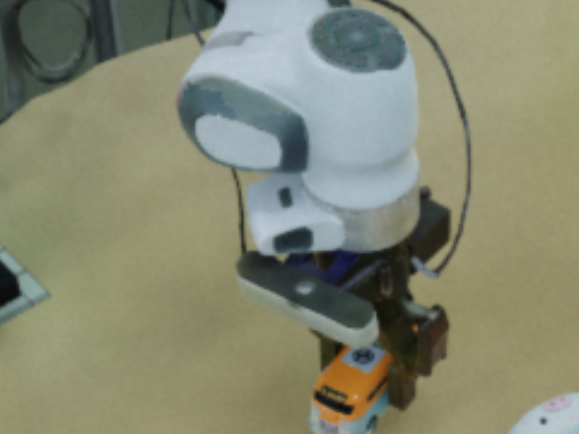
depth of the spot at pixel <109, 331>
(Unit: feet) approximately 5.9ft
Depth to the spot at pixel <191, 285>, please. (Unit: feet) approximately 6.0ft
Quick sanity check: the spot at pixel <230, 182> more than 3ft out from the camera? yes
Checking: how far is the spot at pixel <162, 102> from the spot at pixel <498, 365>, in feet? approximately 1.6ft
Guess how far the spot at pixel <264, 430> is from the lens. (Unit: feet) approximately 5.6ft
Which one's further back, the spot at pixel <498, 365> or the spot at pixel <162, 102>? the spot at pixel <162, 102>
